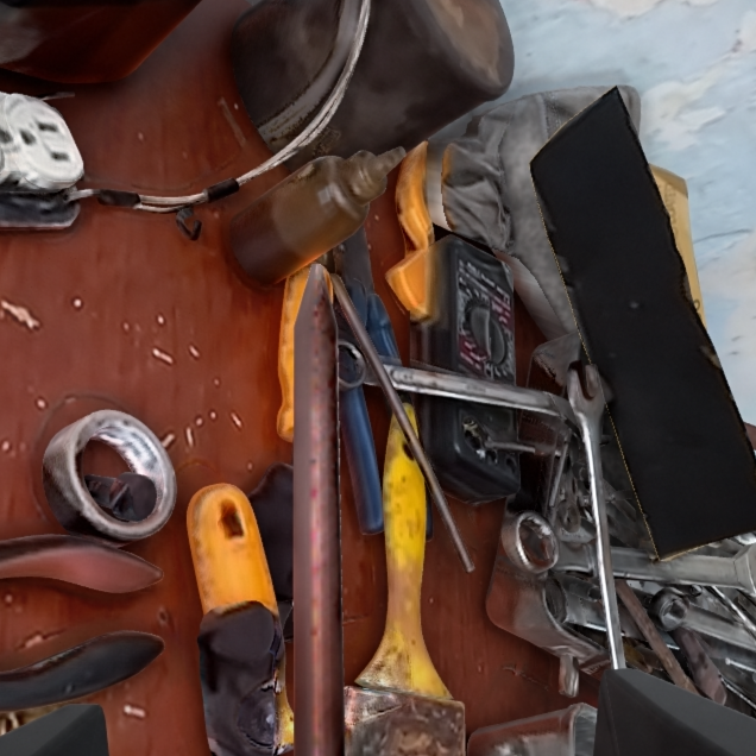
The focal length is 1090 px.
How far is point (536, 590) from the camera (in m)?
0.510
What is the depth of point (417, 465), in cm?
50.1
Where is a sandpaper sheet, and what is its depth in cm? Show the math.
Location: (646, 329)
Opposite edges: (583, 108), (725, 538)
Span in the image = sqrt((725 - 583)^2 + (538 - 108)^2) = 453 px
Real span: about 21.1 cm
Depth = focal length * real span / span in the image = 1090 * 21.1 / 453 = 50.8 cm
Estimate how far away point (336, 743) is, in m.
0.094
